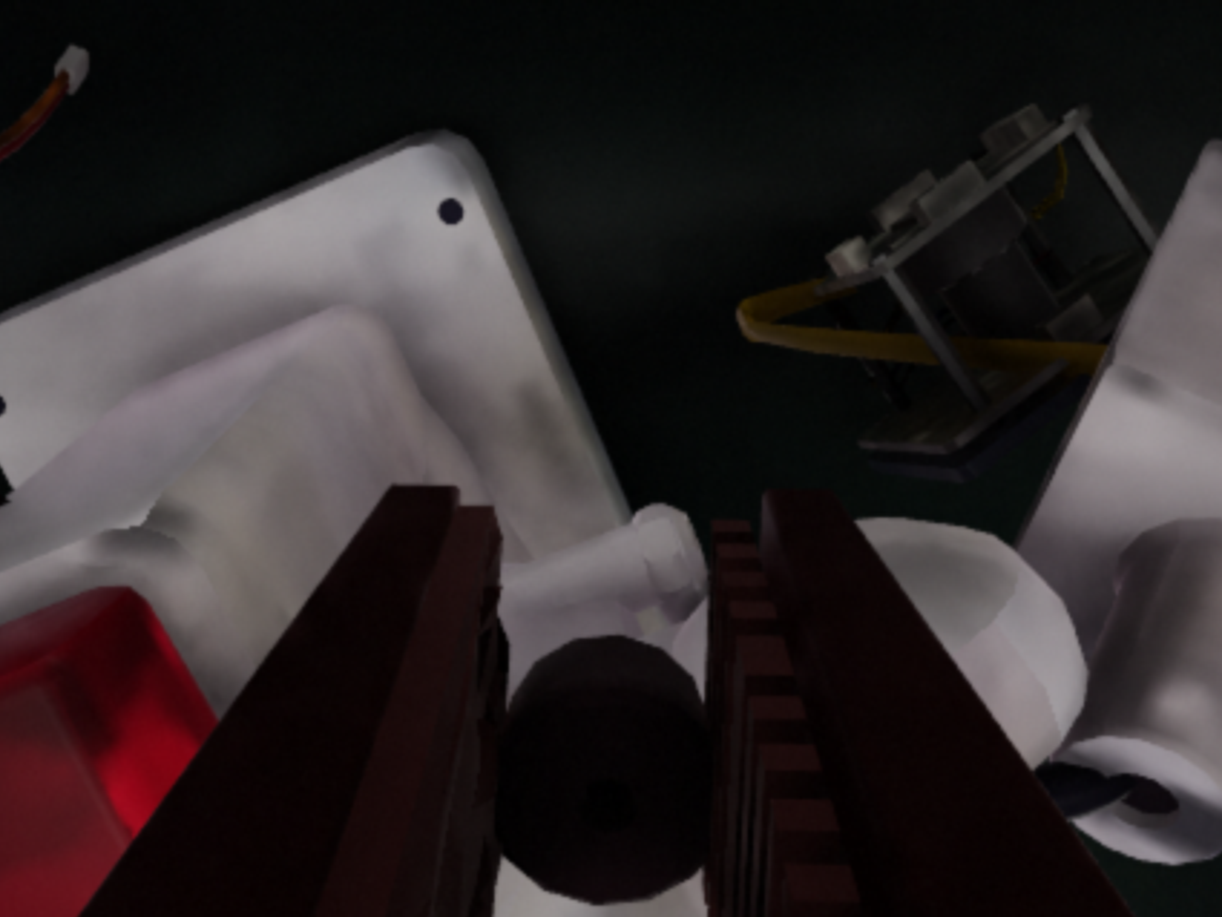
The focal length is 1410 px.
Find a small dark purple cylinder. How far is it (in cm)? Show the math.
Pixel: (605, 728)
Opposite edges: (603, 636), (603, 905)
Size in pixels = 905 − 636 = 269 px
Actual size ≈ 1.5 cm
Depth = focal length × actual size ÷ size in pixels = 1410 × 1.5 ÷ 269 = 7.9 cm
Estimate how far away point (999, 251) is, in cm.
21.4
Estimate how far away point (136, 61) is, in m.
0.261
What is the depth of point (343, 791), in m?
0.045
